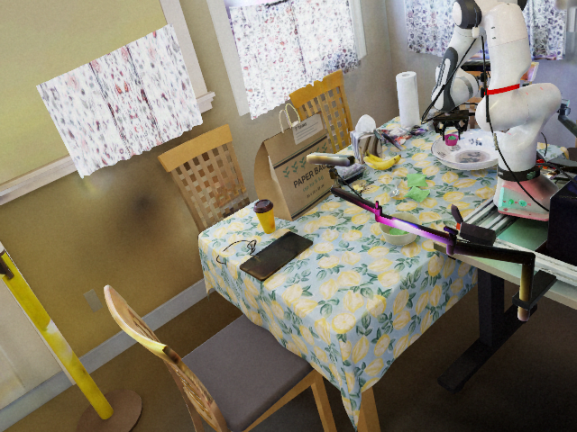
- sensor-to-black tablet near 288,240 distance (m): 1.93
- Distance (the black tablet near 288,240, the chair near 241,381) (m): 0.55
- the point at 480,362 distance from viewpoint (m): 2.02
- range to the yellow post near 112,409 (m): 2.34
- the beige bowl near 405,241 to the yellow post near 112,409 dist (m): 1.62
- excess range of the point at 122,193 relative to the beige bowl near 405,241 (m): 0.75
- the point at 528,242 distance from viewpoint (m): 1.55
